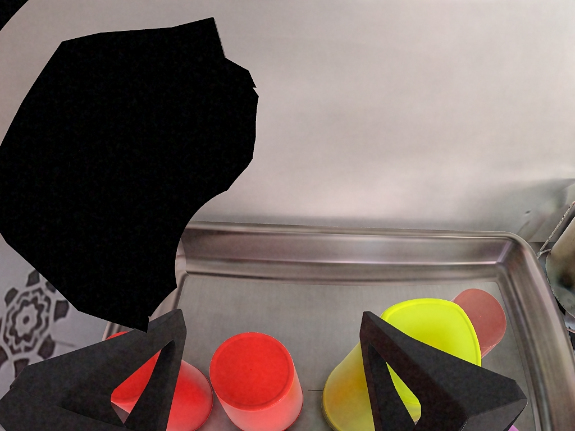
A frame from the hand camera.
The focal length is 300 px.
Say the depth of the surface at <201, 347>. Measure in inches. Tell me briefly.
10.6 in from the camera.
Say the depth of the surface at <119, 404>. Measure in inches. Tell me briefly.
5.5 in from the camera.
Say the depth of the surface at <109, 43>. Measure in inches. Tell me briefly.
0.5 in from the camera.
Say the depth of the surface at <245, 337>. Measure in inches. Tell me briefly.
6.9 in from the camera.
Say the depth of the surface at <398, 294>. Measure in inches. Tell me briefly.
12.3 in from the camera.
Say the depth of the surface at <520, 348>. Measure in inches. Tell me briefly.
9.9 in from the camera.
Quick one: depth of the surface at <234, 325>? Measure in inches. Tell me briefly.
Its depth is about 11.4 in.
